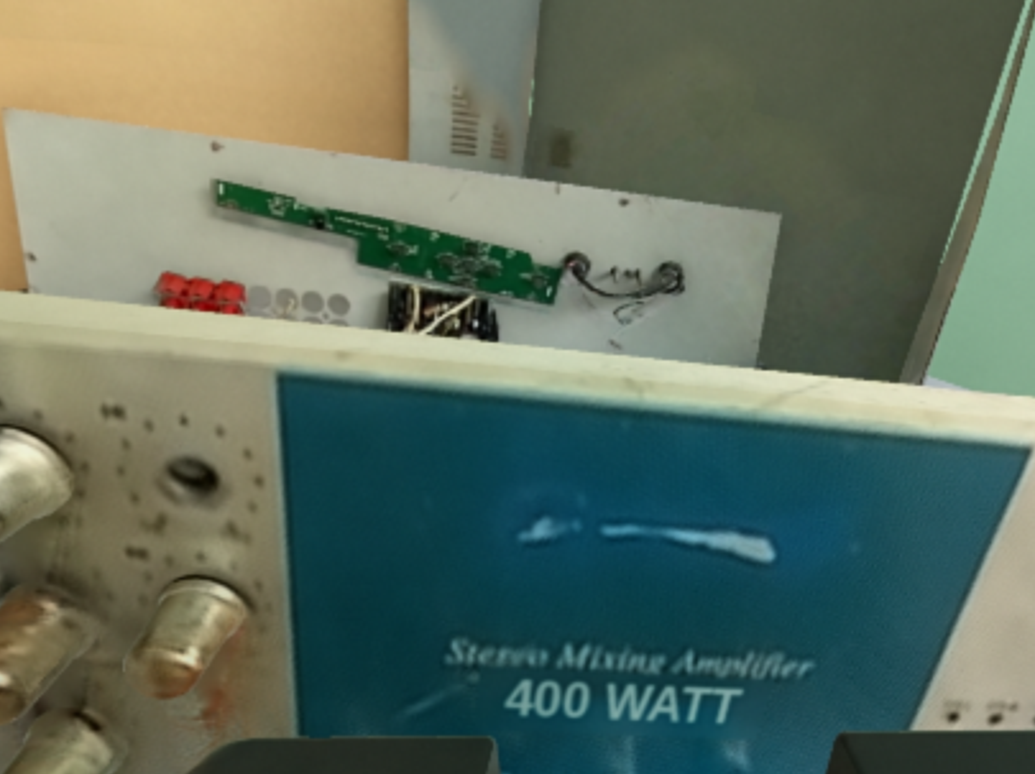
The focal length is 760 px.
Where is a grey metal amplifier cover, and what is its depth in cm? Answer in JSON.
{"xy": [632, 29], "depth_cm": 59.9}
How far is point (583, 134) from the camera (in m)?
0.651
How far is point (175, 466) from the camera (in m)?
0.125
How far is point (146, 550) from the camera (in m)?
0.131
